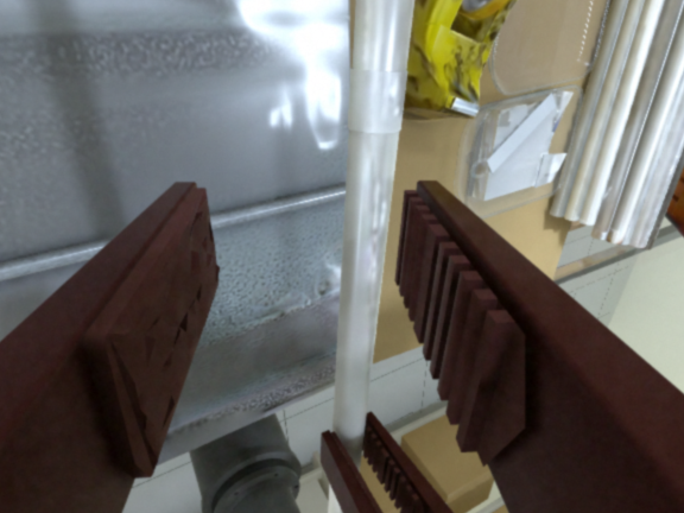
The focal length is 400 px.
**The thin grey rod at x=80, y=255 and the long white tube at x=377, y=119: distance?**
~20.2 cm

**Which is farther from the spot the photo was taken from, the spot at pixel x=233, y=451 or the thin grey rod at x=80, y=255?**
the spot at pixel x=233, y=451

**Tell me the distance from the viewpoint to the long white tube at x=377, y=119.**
~10.9 cm

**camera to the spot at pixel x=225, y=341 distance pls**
~31.2 cm

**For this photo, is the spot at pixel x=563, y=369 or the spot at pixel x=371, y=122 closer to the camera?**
the spot at pixel x=563, y=369

